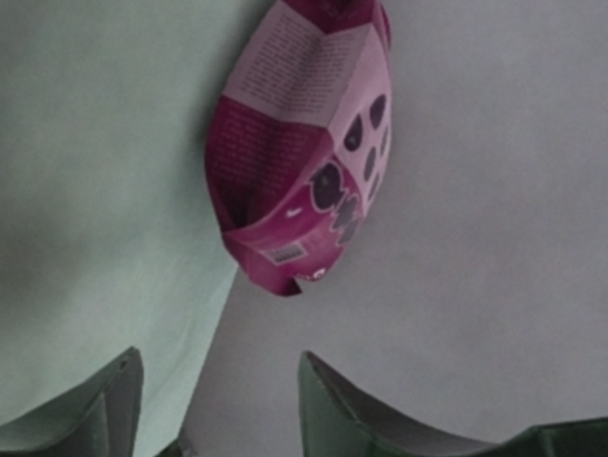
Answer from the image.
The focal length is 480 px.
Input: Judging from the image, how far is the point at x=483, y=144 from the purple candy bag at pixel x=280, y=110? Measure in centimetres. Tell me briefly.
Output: Approximately 19.3 cm.
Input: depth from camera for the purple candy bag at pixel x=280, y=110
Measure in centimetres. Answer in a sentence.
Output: It's roughly 20.2 cm from the lens.
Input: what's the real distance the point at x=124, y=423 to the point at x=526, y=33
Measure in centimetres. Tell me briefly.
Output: About 36.9 cm.
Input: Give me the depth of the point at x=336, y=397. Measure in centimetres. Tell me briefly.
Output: Depth: 10.3 cm.
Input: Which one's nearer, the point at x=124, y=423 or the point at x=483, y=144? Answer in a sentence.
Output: The point at x=124, y=423 sits closer.
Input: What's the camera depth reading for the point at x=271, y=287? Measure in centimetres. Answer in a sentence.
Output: The depth is 27.3 cm.
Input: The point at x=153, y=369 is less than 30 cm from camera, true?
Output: yes
